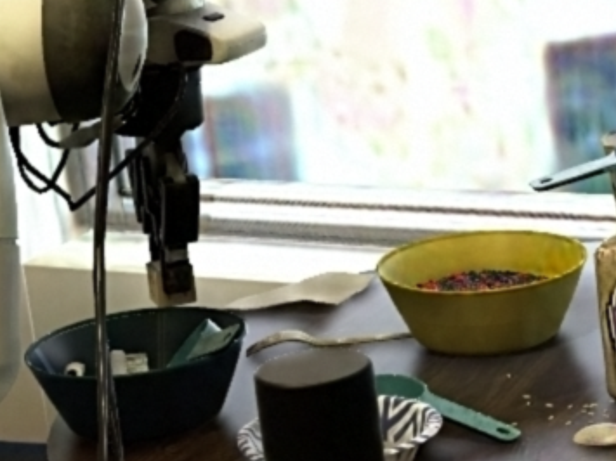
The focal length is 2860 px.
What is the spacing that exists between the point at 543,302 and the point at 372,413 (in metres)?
1.27

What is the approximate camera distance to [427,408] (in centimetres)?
209.2

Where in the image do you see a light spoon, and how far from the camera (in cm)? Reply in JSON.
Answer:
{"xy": [613, 432], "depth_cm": 207.7}

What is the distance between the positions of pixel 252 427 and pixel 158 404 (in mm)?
109

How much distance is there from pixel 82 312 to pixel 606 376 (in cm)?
141.9

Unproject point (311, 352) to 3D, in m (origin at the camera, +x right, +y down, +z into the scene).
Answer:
(0.001, 0.045, 1.054)

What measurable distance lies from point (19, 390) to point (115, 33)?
2.04m

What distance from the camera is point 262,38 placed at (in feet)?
7.03

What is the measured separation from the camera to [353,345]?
2.39 metres

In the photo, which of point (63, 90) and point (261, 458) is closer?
point (63, 90)

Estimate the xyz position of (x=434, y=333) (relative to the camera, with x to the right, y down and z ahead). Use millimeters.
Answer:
(102, 84, 2312)

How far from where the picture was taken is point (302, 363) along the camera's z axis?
3.423ft

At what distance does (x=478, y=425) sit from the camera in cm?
211.5

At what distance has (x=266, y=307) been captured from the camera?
2.52m

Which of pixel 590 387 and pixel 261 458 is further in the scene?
pixel 590 387

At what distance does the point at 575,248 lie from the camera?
2374 mm

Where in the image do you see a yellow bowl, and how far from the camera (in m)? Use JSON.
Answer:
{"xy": [535, 304], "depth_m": 2.287}

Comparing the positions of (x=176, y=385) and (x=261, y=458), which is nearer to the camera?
(x=261, y=458)

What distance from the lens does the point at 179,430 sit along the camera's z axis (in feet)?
7.22
